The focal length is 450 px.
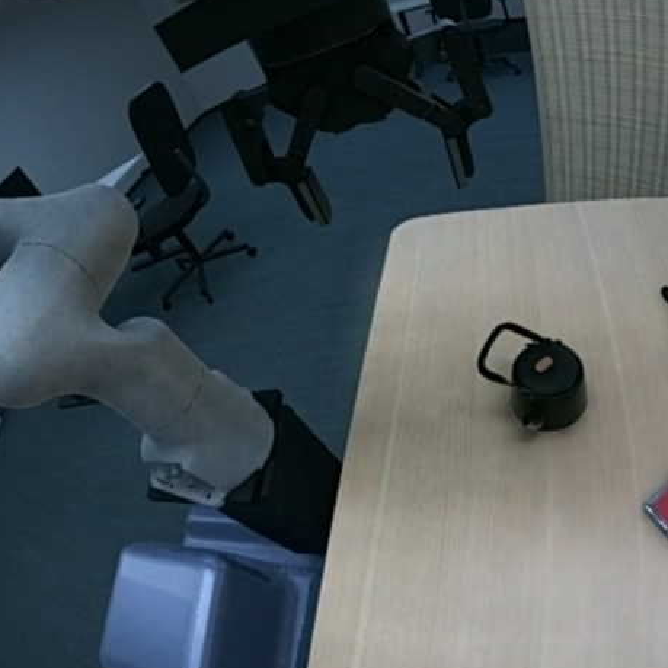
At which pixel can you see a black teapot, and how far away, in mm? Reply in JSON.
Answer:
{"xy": [546, 411], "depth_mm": 419}

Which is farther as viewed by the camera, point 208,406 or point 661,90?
point 661,90

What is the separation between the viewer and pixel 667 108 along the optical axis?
76.9 cm

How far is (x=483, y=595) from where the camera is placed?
35.8 cm

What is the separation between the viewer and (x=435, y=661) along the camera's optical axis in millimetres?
333

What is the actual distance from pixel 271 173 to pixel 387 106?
0.083 metres

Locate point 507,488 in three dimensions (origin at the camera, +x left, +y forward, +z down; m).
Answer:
(-0.182, 0.422, 0.160)

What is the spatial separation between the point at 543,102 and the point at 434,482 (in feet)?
3.472

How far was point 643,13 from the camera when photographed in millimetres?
641

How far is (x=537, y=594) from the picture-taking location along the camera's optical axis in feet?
1.105

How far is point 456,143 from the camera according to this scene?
23.9cm

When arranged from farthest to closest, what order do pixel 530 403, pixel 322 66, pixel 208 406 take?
1. pixel 208 406
2. pixel 530 403
3. pixel 322 66

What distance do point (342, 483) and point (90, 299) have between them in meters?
0.346

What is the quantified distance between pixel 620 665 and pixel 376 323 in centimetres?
54.2

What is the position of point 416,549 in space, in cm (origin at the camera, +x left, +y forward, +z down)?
(-8.4, 41.9, 22.3)

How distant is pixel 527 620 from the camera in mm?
324

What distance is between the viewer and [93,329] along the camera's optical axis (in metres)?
0.371

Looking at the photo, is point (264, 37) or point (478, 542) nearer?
point (264, 37)
